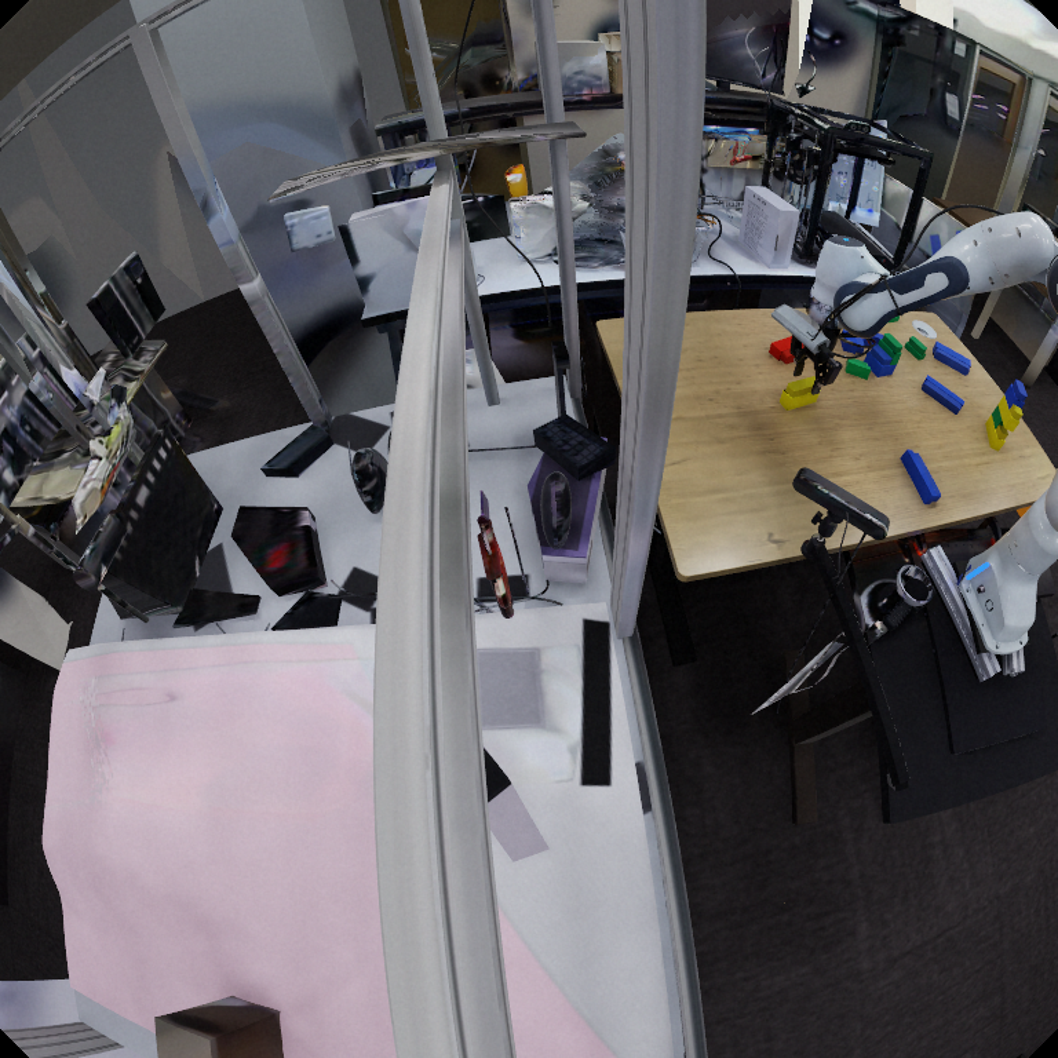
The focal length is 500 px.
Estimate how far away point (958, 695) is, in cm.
68.1
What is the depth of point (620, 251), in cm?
124.8
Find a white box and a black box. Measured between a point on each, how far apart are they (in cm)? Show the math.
White box: at (762, 215), depth: about 119.1 cm
Black box: at (558, 442), depth: about 95.2 cm
Gap in the image plane: about 101.1 cm
Depth gap = 119.1 - 95.2 = 23.9 cm
Distance = sqrt(gap in the image plane^2 + depth gap^2) = sqrt(101.1^2 + 23.9^2) = 103.9 cm
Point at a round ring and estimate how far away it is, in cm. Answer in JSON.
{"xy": [909, 599], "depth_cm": 76.5}
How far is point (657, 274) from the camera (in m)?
0.307
